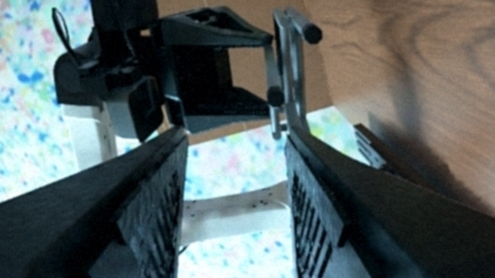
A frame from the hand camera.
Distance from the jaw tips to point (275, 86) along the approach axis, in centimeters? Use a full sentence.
Projected onto the approach axis, the distance from the fingertips to point (275, 86) comes to 4.2 cm.

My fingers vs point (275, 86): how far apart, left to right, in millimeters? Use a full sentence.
The lateral offset of point (275, 86) from the gripper fingertips is 17 mm to the right.

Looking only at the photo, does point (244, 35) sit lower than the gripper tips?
No.

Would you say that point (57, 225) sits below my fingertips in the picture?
Yes.

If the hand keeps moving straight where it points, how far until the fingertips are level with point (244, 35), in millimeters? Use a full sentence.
Only counting the approach direction, point (244, 35) is forward of the fingertip plane by 130 mm.

